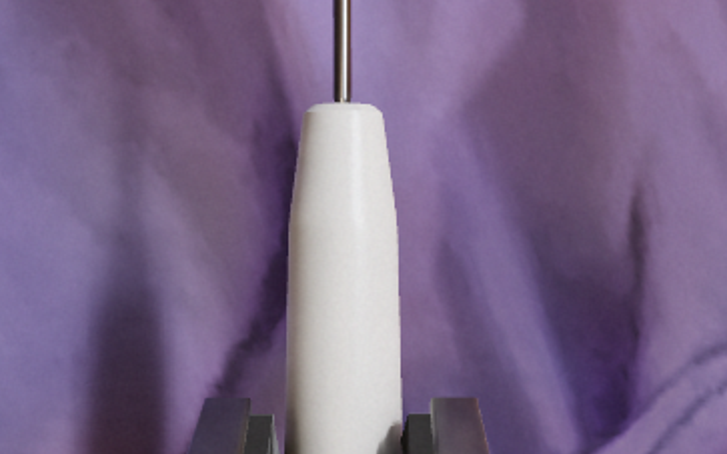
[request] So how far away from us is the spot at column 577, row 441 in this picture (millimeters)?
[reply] I'd say 165 mm.
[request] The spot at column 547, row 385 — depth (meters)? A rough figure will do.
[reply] 0.16 m from the camera.
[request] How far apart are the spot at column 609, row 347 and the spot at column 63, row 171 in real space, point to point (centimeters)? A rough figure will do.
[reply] About 8 cm.
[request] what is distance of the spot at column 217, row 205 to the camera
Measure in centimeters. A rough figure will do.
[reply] About 15 cm from the camera.
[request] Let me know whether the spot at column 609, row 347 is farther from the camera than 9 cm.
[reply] Yes.
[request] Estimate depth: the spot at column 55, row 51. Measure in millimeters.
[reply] 142 mm from the camera.
